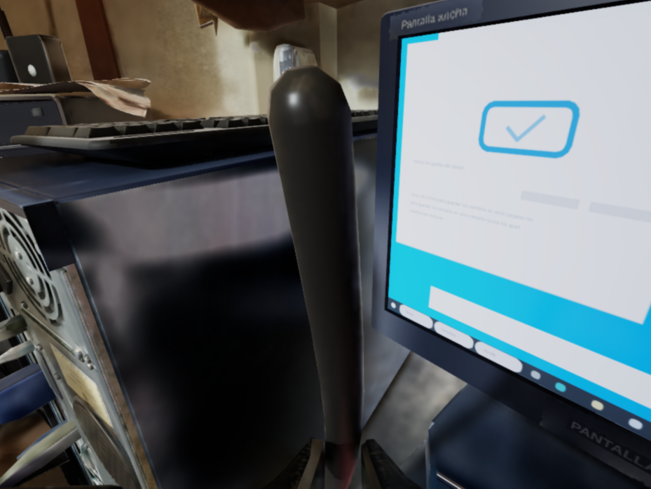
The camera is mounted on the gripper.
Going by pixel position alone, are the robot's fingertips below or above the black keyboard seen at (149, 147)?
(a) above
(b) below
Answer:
(b) below
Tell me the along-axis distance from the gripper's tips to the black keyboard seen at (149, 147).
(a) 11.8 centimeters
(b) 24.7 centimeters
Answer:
(a) 11.8 centimeters
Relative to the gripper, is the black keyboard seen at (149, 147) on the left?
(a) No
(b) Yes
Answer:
(b) Yes
